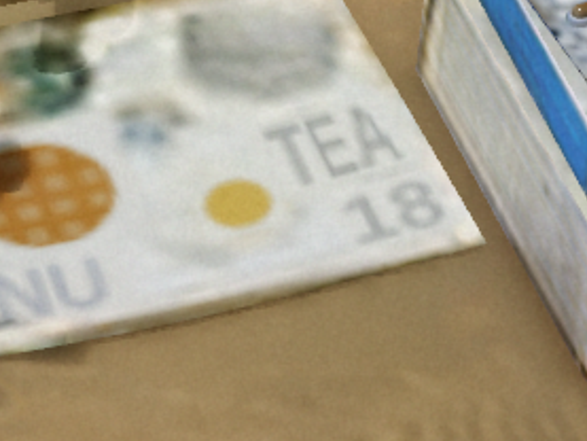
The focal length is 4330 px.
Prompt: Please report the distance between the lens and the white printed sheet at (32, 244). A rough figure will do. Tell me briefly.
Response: Somewhere near 1.4 m.

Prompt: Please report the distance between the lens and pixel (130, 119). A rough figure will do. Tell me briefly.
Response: Around 1.4 m.

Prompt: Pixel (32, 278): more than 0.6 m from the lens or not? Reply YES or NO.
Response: YES

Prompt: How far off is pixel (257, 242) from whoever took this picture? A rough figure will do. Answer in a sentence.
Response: Its depth is about 1.4 m.

